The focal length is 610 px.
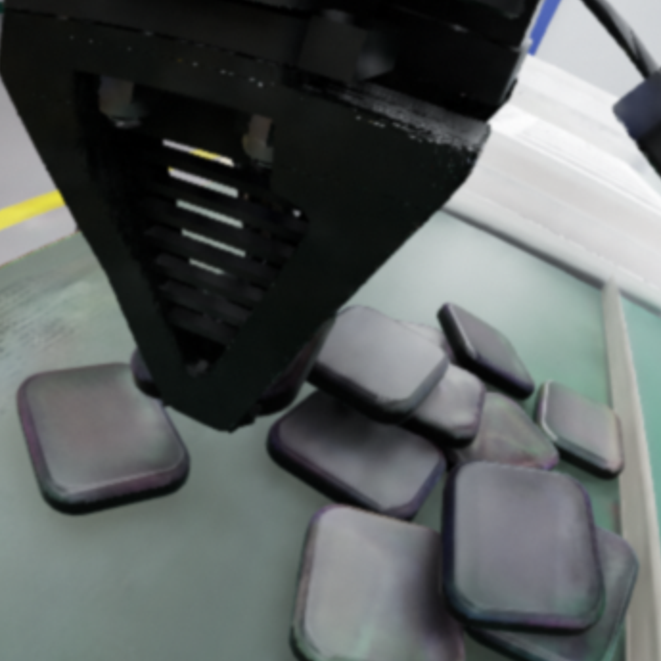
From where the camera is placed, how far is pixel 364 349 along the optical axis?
0.17m

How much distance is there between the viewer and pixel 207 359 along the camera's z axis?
0.11 m

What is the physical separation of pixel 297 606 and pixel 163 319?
0.06 meters

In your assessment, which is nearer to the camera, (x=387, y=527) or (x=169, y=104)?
(x=169, y=104)

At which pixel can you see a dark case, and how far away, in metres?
[527,575], 0.118 metres

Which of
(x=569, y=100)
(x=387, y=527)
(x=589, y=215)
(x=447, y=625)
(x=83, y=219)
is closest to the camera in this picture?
(x=83, y=219)

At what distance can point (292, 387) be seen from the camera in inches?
4.72

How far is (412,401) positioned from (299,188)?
99 mm

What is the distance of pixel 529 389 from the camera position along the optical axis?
0.22 meters

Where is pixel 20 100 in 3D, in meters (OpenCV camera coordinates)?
(-0.044, -0.033, 0.075)

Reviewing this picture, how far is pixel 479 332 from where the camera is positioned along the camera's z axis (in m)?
0.23

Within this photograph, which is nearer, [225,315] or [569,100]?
[225,315]

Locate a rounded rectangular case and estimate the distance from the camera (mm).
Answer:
[372, 631], 113 mm

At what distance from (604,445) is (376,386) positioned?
101 mm

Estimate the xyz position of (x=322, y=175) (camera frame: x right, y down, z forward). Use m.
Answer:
(-0.001, -0.017, 0.067)

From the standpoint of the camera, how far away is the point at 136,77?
66mm

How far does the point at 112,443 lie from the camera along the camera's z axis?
0.14 metres

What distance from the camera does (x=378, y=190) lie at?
0.07m
